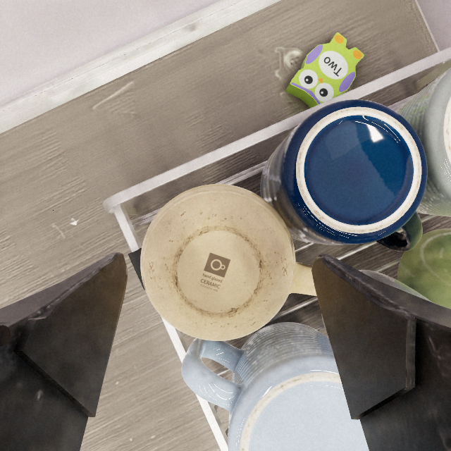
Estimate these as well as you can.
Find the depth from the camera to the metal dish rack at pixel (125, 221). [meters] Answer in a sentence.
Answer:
The z-distance from the camera to the metal dish rack at pixel (125, 221) is 0.233 meters.
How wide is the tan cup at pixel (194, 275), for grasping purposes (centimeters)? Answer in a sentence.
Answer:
The tan cup at pixel (194, 275) has a width of 9.3 centimeters.
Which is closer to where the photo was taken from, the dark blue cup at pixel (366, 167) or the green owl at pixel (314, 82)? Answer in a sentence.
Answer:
Comparing how far the dark blue cup at pixel (366, 167) and the green owl at pixel (314, 82) are from the camera, the nearer is the dark blue cup.
